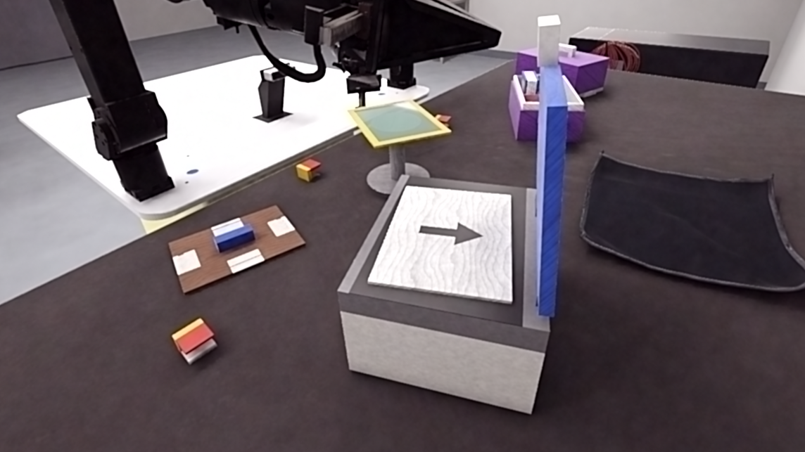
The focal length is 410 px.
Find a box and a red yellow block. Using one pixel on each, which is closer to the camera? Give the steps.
Box: at (396, 345), depth ≈ 31.6 cm
Red yellow block: at (191, 341), depth ≈ 36.1 cm
Depths: 31.6 < 36.1
Closer to the camera: box
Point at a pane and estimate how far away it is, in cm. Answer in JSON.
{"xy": [384, 121], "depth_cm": 56.7}
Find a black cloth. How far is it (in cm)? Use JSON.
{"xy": [734, 240], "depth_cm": 47.1}
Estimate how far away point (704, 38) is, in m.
1.312
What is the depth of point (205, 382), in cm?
34.9
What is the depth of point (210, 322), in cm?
40.5
